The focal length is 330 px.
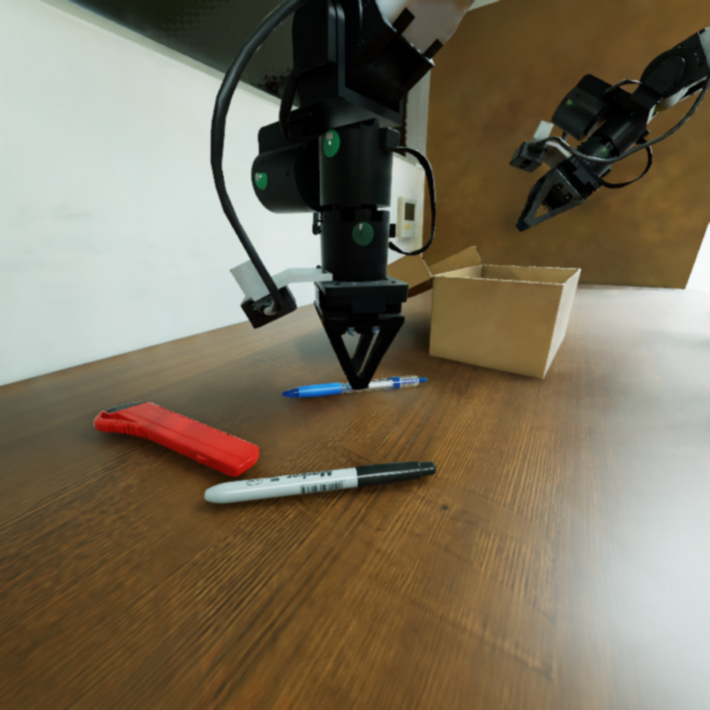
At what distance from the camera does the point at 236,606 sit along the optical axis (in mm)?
136

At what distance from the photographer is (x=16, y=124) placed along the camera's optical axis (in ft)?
1.05

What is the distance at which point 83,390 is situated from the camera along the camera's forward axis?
0.33m

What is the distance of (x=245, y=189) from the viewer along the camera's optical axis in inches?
21.66

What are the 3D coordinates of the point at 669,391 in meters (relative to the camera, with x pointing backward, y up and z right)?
(-0.320, -0.036, 0.309)

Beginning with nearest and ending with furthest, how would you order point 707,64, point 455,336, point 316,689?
1. point 316,689
2. point 455,336
3. point 707,64

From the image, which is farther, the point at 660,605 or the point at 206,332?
the point at 206,332

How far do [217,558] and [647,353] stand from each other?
1.731 ft

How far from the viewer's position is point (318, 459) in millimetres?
225

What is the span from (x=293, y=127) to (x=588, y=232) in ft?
3.44

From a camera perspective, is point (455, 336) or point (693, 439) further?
point (455, 336)

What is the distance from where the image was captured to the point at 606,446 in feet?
0.78

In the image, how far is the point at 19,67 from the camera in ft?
1.03

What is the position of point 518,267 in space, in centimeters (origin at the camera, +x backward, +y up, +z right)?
(-49.5, 13.3, 24.8)

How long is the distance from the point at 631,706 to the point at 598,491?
0.11 meters

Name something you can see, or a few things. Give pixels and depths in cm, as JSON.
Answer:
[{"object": "red box cutter", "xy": [222, 454], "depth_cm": 21.3}, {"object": "brown cardboard container", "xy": [505, 317], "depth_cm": 35.0}, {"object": "blue pen", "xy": [326, 387], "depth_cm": 31.0}]

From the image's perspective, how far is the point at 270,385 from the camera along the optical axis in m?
0.34

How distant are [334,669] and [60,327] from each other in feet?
1.46
